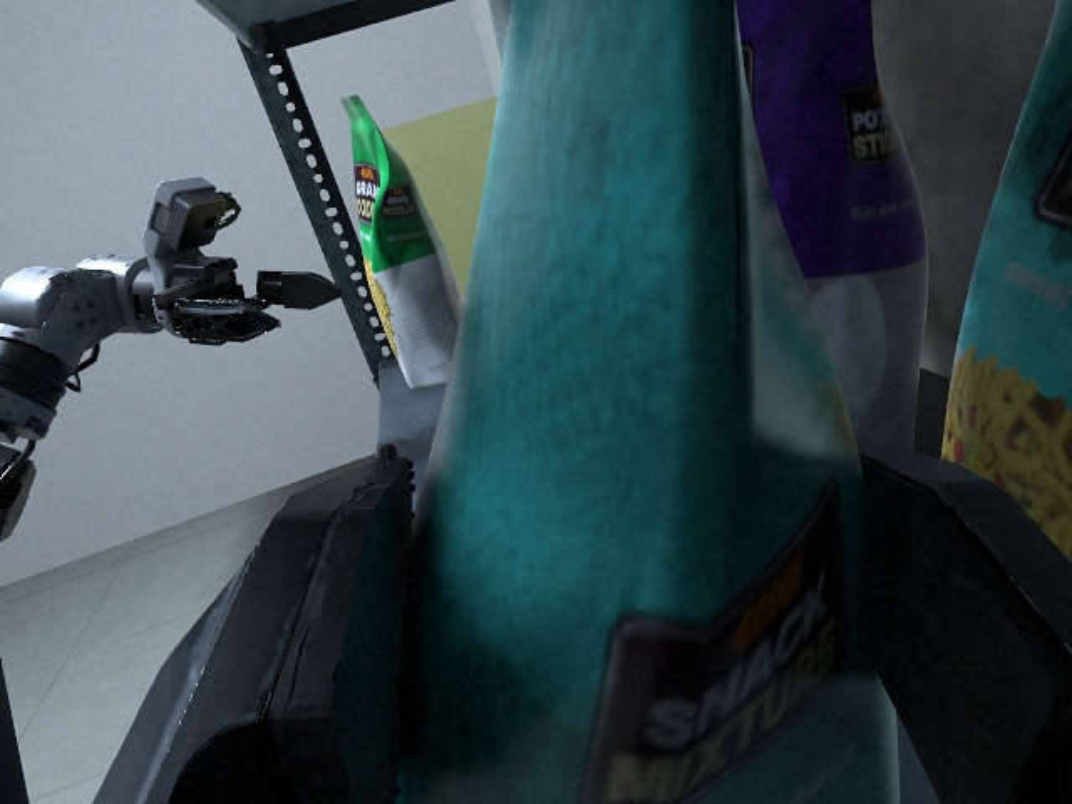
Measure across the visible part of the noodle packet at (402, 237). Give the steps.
Physical size ≈ 7.7 cm
Edge pixels: (362, 252), (435, 226)
Size in the image = √((435 − 362)² + (252 − 226)²) = 77 px
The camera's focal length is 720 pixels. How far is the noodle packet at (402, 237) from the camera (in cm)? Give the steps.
Depth = focal length × physical size ÷ size in the image = 720 × 7.7 ÷ 77 = 72.0 cm
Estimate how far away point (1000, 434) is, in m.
0.187
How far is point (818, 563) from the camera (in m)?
0.067
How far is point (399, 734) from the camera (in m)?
0.082
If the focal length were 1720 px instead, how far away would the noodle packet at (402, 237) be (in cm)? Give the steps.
Depth = focal length × physical size ÷ size in the image = 1720 × 7.7 ÷ 77 = 172.0 cm
